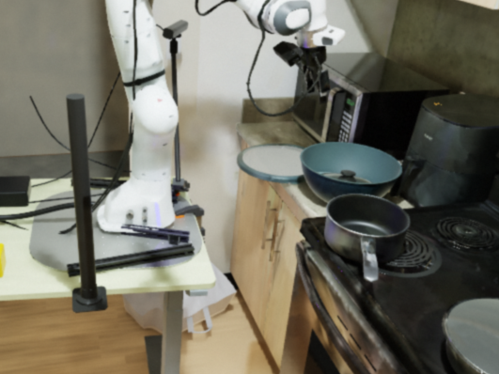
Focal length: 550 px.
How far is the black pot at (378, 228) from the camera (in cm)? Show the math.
Real size ~ 20.7 cm
Edges: (330, 200), (397, 255)
Apparent size = sqrt((397 - 330)**2 + (255 - 200)**2) = 87 px
Depth = focal length * real size / apparent size = 550 * 20.7 / 87 = 130.9 cm
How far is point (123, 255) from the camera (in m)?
1.410
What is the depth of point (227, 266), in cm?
262.8
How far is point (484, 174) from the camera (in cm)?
154.8
